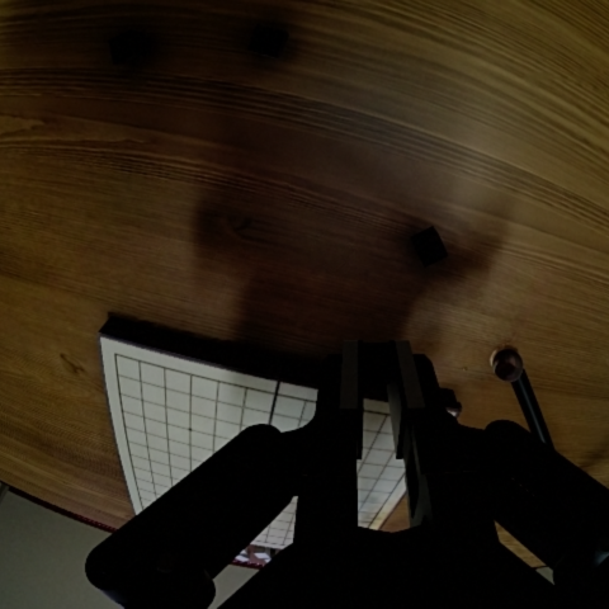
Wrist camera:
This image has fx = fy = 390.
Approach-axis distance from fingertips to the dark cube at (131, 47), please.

3.3 cm.

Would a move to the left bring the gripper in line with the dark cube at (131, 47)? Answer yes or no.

Yes.

